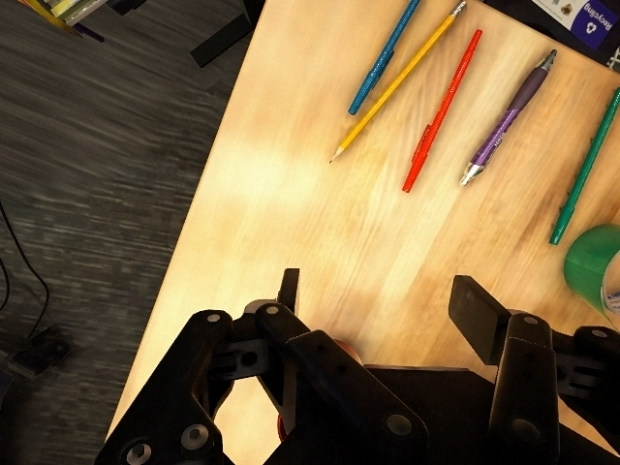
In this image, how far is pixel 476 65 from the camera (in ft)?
1.028

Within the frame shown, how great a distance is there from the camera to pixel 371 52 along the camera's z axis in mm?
310

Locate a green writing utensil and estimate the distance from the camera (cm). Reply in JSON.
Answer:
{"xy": [613, 105], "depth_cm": 31.6}

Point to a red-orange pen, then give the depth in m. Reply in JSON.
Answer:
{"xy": [468, 56], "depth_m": 0.304}

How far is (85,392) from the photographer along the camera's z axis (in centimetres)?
150.8

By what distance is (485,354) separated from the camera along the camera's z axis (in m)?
0.130

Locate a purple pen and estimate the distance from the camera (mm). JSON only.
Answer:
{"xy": [487, 146], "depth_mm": 316}

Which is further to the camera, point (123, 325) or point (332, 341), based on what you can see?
point (123, 325)

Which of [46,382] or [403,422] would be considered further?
[46,382]

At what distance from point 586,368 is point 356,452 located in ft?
0.281

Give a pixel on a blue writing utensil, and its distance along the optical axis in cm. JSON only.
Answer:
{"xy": [401, 27], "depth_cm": 29.8}

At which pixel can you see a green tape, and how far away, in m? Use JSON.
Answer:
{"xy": [588, 261], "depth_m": 0.325}

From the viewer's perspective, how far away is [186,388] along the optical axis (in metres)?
0.080

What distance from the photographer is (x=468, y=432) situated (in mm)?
74

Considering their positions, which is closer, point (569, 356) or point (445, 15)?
point (569, 356)

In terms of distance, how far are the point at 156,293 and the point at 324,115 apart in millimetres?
1318

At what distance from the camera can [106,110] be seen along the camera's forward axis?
1.259m

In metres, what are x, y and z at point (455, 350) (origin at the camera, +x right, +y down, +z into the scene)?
(0.158, 0.127, 0.373)

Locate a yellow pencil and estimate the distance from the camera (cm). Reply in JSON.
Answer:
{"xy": [355, 132], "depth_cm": 31.7}

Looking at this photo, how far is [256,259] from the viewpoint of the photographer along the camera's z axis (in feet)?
1.142

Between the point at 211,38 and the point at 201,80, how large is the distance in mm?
144

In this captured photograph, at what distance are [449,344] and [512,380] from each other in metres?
0.319

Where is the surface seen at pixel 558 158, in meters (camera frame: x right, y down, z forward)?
(0.240, -0.071, 0.332)
